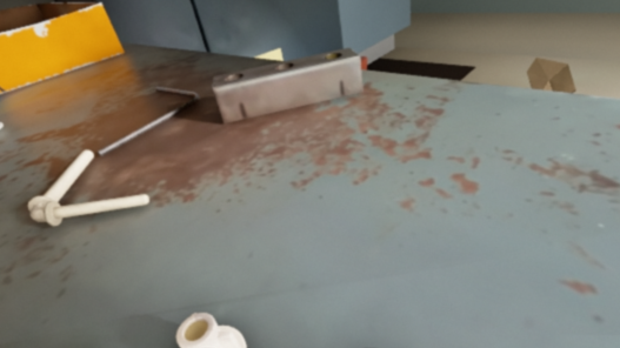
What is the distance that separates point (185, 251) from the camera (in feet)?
0.58

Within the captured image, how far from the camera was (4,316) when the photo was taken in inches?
6.36

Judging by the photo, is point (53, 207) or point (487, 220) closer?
point (487, 220)

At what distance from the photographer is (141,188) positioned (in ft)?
0.76

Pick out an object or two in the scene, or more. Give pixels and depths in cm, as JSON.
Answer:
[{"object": "metal block", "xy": [255, 89], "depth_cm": 28.5}]

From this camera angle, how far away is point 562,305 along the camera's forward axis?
0.12m

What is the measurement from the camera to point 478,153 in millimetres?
204

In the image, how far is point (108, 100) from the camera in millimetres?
398

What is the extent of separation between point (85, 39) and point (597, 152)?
63.4 cm

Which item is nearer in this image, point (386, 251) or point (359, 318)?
point (359, 318)

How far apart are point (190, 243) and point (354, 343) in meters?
0.10

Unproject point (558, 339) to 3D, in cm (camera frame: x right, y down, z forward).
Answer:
(8.0, 5.3, 11.3)

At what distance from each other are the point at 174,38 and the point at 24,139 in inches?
52.00

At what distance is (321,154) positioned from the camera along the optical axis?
23.1 cm

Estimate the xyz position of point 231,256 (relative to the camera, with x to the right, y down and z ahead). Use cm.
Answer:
(-3.6, 3.9, 16.9)

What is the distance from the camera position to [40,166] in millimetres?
285

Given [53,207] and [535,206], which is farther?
[53,207]

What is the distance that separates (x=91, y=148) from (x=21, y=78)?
1.048 feet
